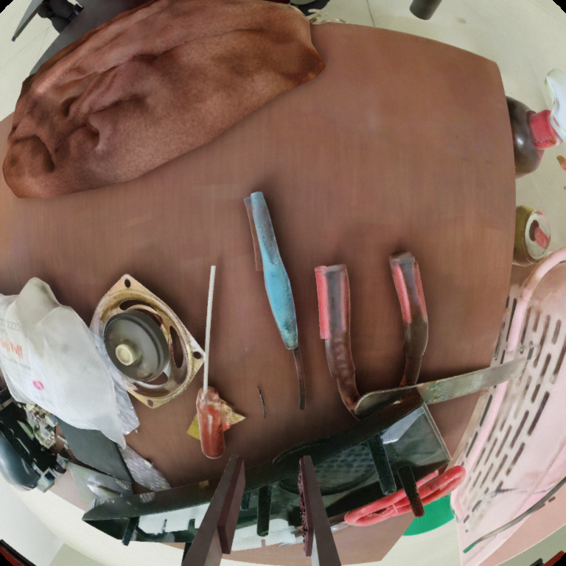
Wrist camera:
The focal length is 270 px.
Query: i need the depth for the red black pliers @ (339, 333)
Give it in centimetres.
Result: approximately 14.1 cm
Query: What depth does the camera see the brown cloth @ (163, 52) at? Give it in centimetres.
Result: approximately 10.8 cm
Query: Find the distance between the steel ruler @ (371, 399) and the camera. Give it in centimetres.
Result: approximately 14.9 cm
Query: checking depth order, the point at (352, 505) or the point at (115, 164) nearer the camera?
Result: the point at (115, 164)
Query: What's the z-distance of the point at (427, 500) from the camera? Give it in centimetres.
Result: approximately 18.2 cm
